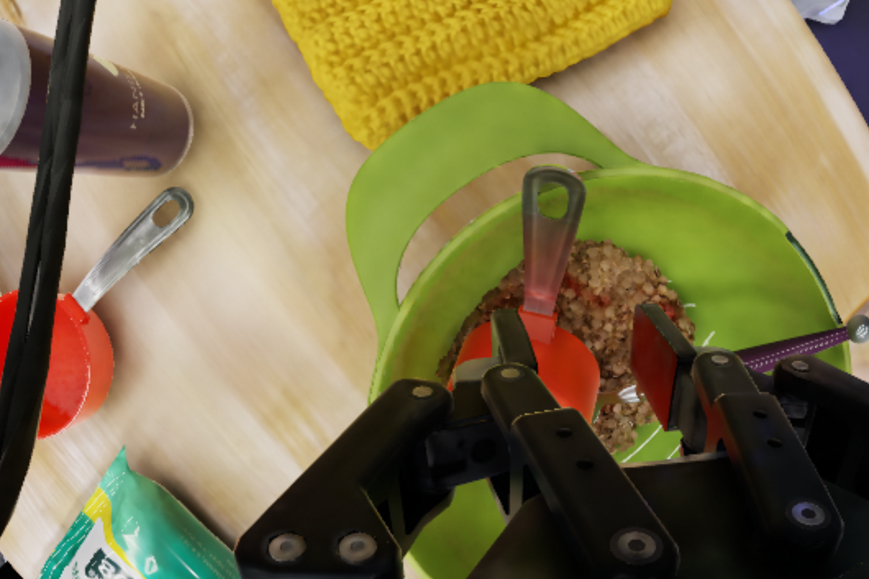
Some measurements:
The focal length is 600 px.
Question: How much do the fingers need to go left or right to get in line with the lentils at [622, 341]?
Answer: 43 millimeters to the right

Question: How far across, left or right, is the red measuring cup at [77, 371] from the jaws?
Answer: 234 millimeters to the left

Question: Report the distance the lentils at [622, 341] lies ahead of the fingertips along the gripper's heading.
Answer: about 88 millimeters

